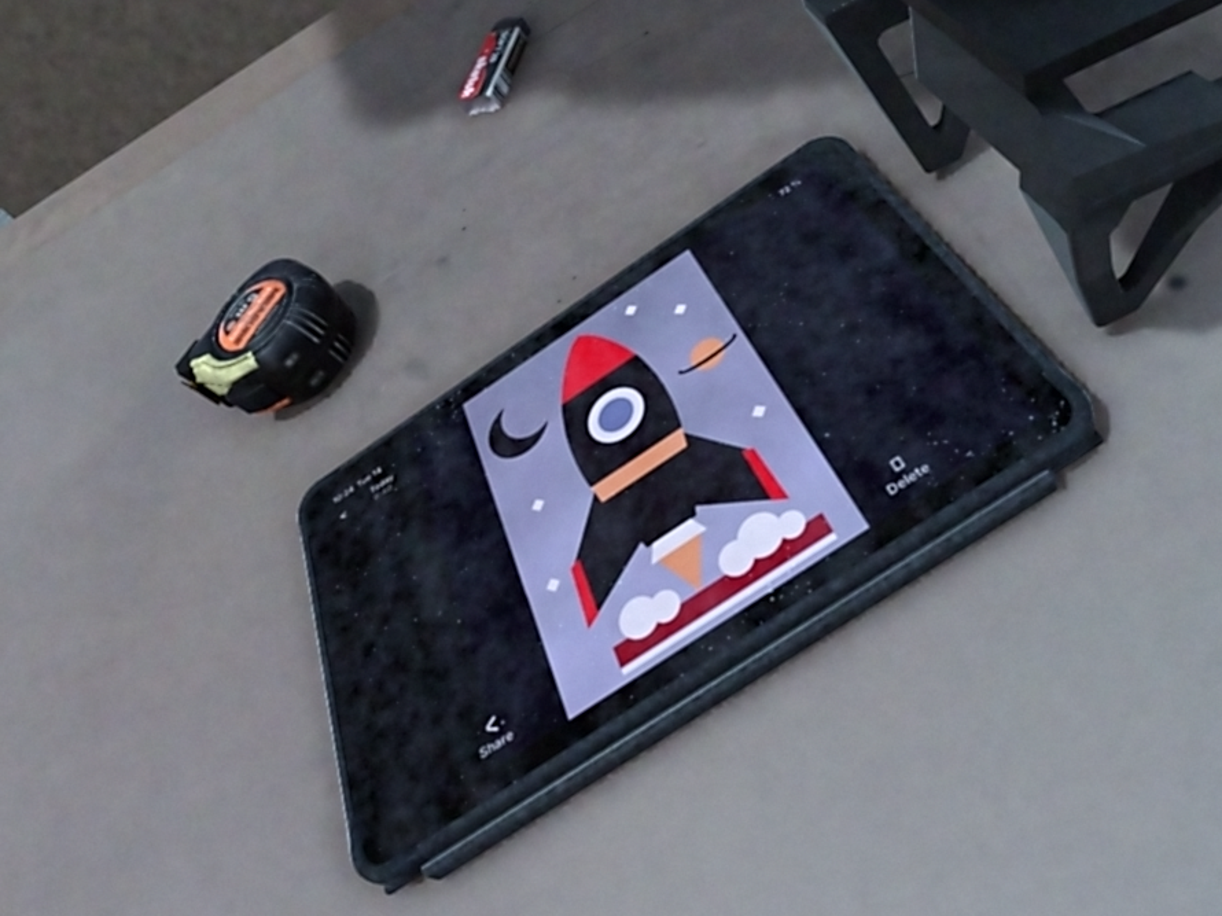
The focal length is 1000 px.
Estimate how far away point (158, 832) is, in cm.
36.3
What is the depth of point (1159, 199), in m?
0.316
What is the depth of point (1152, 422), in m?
0.281
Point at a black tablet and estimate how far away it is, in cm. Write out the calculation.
Position in the image: (780, 467)
Opposite edges: (326, 698), (980, 285)
Size in the image = √((980 − 326)² + (698 − 285)²) = 773 px
Actual size ≈ 25.7 cm
Distance from the camera = focal length × actual size ÷ size in the image = 1000 × 25.7 ÷ 773 = 33.2 cm
